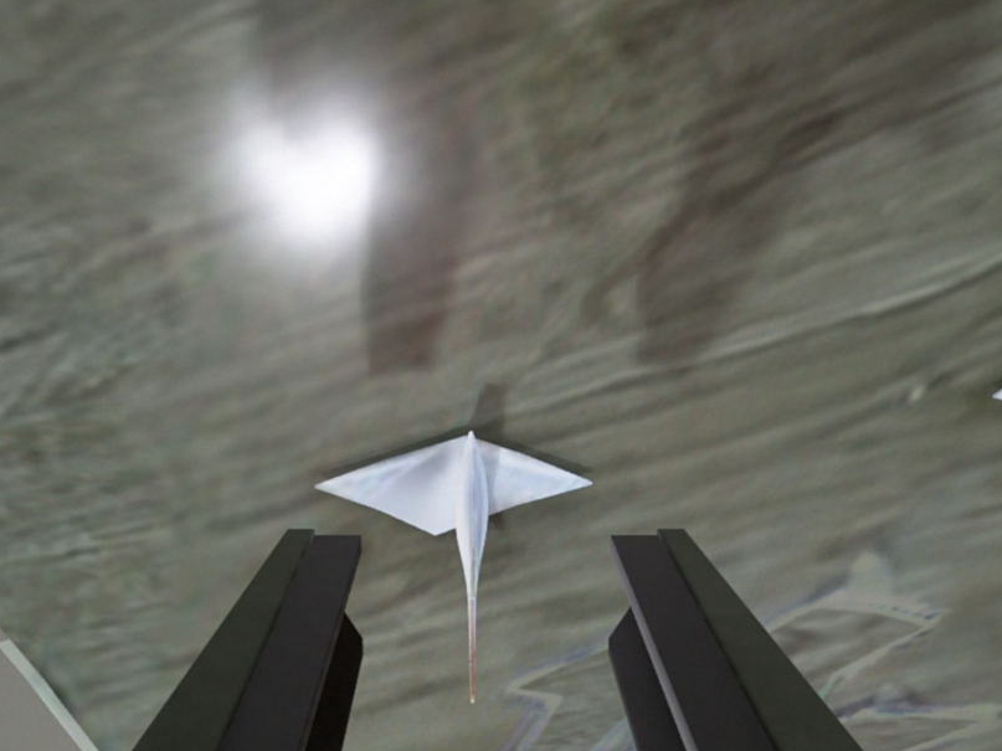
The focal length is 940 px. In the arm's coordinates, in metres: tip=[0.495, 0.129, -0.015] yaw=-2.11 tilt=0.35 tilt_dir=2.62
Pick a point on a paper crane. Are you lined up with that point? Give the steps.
Paper crane: pixel (478, 487)
Where the gripper would land: (479, 404)
Offset right in the picture ≈ 0.000 m
Offset up in the picture ≈ -0.004 m
Picture right, in the arm's axes = (cos(yaw), sin(yaw)) = (cos(-2.11), sin(-2.11)) = (-0.513, -0.858)
Picture up, in the arm's axes = (-sin(yaw), cos(yaw)) = (0.858, -0.513)
Move = offset right × picture right + offset up × picture up = 0.000 × (-0.513, -0.858) + (-0.004) × (0.858, -0.513) = (-0.003, 0.002) m
New position = tip + move = (0.495, 0.129) + (-0.003, 0.002) = (0.492, 0.131) m
Distance to move = √((-0.003)² + 0.002²) = 0.004 m
Lined up (within 0.02 m)? 0.004 < 0.02, so yes
